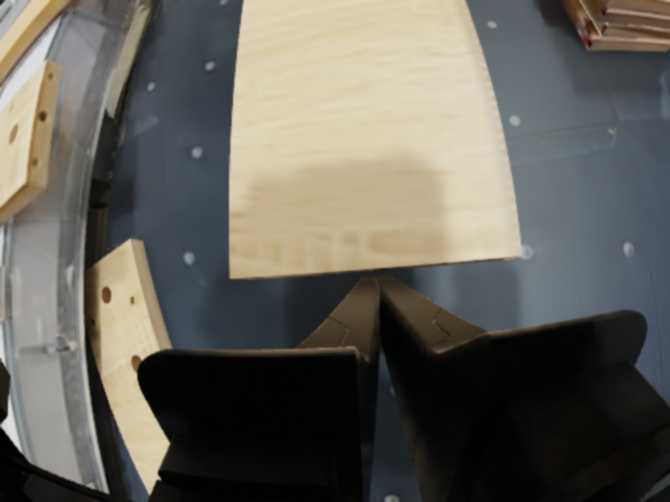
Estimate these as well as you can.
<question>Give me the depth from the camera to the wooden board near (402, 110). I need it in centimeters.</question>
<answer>9.9cm</answer>
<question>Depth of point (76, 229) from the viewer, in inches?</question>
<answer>8.8in</answer>
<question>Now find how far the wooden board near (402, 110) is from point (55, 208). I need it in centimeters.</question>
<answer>25.6cm</answer>
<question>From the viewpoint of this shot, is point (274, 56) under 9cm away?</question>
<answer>No</answer>
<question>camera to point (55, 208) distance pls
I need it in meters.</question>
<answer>0.202m</answer>
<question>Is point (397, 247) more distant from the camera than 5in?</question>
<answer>No</answer>
